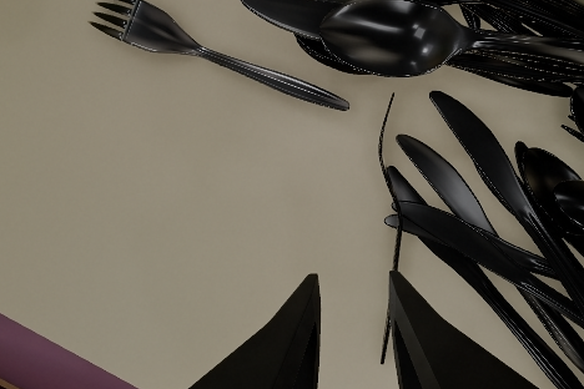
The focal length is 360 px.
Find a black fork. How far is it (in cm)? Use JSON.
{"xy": [384, 172], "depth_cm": 17.0}
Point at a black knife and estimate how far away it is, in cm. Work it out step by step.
Pixel: (469, 243)
Endpoints: (404, 200), (576, 308)
Size in the image = sqrt((576 - 404)^2 + (308 - 200)^2) = 203 px
True size ≈ 10.5 cm
Depth = focal length * true size / size in the image = 360 * 10.5 / 203 = 18.6 cm
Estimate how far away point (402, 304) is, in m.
0.09
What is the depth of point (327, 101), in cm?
17.6
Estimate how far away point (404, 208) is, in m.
0.19
